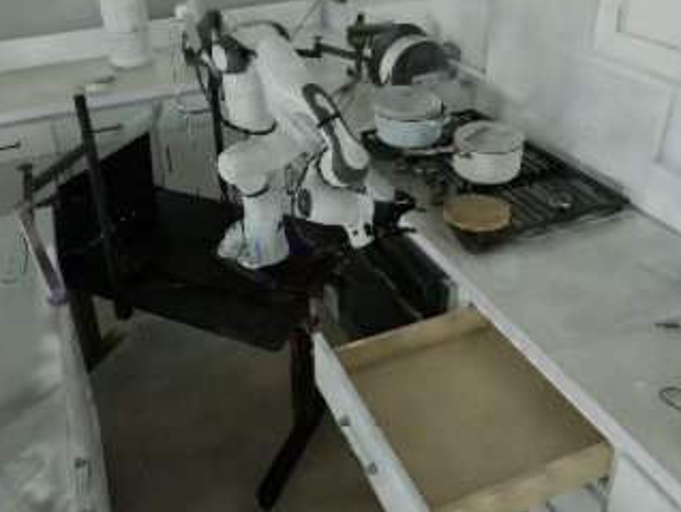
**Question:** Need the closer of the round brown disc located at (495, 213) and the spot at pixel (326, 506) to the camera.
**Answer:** The round brown disc located at (495, 213).

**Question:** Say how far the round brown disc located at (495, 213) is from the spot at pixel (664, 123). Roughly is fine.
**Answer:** 0.5 m.

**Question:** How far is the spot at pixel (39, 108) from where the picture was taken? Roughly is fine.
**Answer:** 2.7 m.

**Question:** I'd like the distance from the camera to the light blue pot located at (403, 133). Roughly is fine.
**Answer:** 2.1 m.

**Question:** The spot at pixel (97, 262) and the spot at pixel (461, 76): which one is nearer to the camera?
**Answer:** The spot at pixel (97, 262).

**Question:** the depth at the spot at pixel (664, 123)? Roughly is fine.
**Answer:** 1.8 m.

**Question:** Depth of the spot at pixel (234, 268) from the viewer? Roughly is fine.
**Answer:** 2.0 m.

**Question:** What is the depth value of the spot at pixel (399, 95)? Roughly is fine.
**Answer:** 2.2 m.

